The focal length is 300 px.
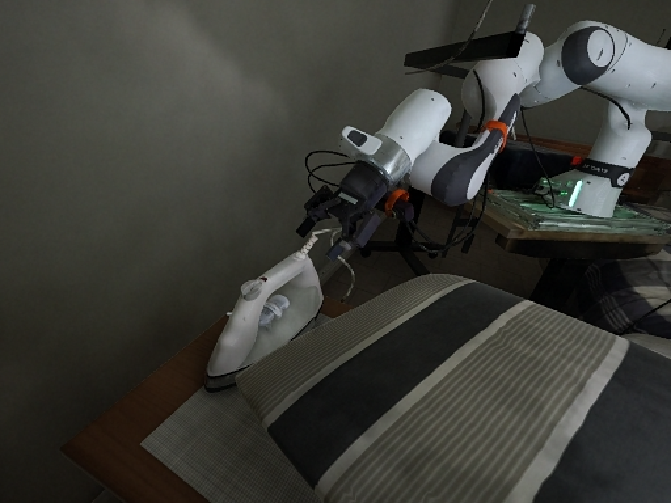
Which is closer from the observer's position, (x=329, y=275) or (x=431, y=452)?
(x=431, y=452)

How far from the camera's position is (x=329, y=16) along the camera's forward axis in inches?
39.31

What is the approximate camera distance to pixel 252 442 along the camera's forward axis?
0.377 metres

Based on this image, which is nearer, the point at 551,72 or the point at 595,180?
the point at 551,72

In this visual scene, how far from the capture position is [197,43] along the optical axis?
608 mm

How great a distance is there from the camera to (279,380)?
0.303 metres

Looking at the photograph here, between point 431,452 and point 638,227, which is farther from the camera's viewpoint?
point 638,227

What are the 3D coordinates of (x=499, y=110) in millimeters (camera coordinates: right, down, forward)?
(304, -261, 559)

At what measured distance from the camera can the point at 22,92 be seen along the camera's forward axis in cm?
40.5

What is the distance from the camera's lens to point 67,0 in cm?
41.7

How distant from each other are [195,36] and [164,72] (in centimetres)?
10.8

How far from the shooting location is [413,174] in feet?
1.888

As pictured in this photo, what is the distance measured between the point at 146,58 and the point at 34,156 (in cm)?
24.5

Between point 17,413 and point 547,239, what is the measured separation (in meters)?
1.222

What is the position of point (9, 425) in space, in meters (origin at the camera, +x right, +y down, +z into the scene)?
(-0.555, 0.296, 0.515)

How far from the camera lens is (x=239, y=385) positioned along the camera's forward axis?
1.082 ft

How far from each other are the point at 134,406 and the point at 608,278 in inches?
51.77

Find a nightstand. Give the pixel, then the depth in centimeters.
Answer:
(129, 422), 38.0 centimeters
